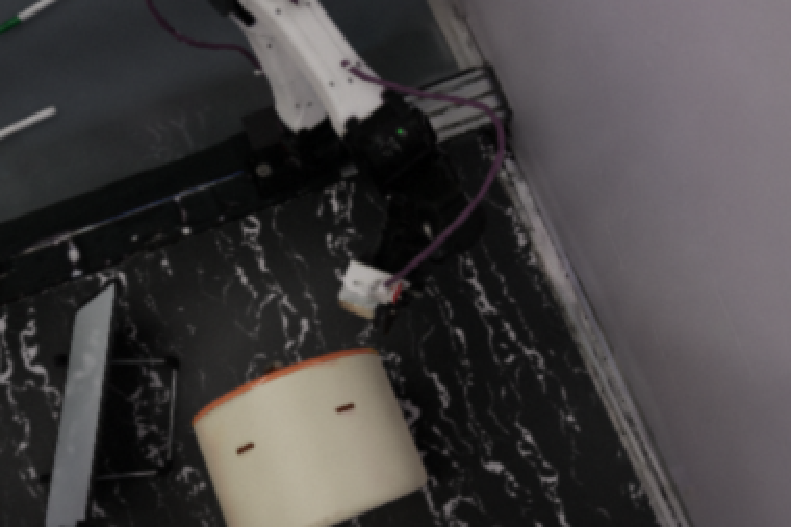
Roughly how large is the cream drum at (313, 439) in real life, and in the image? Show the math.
Physical size ≈ 22.6 cm
Endpoints: (212, 481), (399, 404)
Size in pixels = sqrt((399 - 212)^2 + (481 - 404)^2) = 202 px
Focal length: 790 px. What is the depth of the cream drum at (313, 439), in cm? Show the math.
Distance from the camera = focal length * physical size / size in pixels = 790 * 22.6 / 202 = 88.4 cm
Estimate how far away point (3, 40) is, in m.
1.230
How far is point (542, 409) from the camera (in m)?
1.097
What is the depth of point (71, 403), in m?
1.021
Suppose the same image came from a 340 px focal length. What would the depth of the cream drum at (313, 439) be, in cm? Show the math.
Distance from the camera = focal length * physical size / size in pixels = 340 * 22.6 / 202 = 38.0 cm
